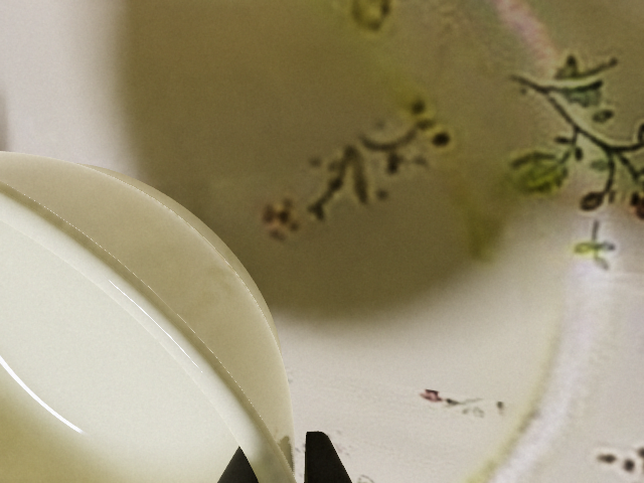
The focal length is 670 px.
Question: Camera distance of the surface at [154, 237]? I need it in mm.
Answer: 90 millimetres.

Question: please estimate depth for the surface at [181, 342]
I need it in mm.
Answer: 71 millimetres.

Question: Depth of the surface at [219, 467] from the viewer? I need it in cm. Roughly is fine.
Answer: 13 centimetres.

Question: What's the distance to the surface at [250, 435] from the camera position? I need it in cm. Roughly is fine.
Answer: 7 centimetres.

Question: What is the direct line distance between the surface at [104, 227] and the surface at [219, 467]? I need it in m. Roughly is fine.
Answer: 0.07 metres.

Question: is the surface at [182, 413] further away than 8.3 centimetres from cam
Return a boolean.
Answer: True

